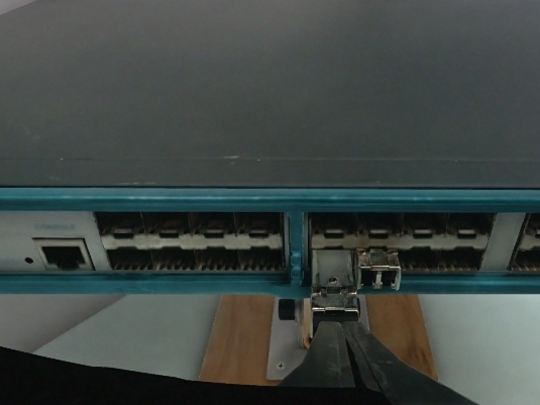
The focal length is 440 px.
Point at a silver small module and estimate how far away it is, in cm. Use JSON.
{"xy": [386, 266], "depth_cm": 13.6}
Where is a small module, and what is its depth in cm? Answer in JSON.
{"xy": [331, 298], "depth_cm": 12.5}
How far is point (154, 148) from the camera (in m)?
0.150
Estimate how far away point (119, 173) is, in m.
0.137
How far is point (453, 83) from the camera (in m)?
0.206
